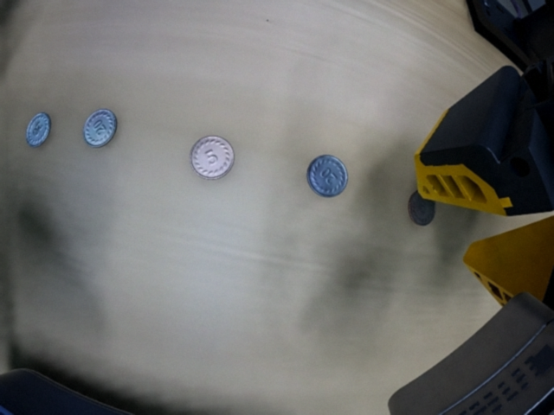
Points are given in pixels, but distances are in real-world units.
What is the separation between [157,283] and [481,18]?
0.367m

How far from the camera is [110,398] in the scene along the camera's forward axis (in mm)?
119

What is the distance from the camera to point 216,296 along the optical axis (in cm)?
13.4

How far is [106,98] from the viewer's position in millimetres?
128

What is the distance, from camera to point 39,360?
0.362 feet

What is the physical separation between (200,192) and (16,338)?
0.616 ft

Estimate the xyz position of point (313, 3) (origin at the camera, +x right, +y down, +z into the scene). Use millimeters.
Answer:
(27, -150, 151)

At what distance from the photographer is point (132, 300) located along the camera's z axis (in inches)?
4.98

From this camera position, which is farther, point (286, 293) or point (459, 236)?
point (459, 236)

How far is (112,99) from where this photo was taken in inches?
5.05

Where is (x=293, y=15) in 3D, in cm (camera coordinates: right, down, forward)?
(1.2, -13.4, 14.8)

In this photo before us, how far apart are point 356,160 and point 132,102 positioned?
13.8 centimetres

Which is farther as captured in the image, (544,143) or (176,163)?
(176,163)

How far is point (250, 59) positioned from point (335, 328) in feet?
0.562

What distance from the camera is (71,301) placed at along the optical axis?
119 millimetres

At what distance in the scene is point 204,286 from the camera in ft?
0.438

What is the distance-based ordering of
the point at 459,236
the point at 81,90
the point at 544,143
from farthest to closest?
the point at 459,236 > the point at 81,90 > the point at 544,143
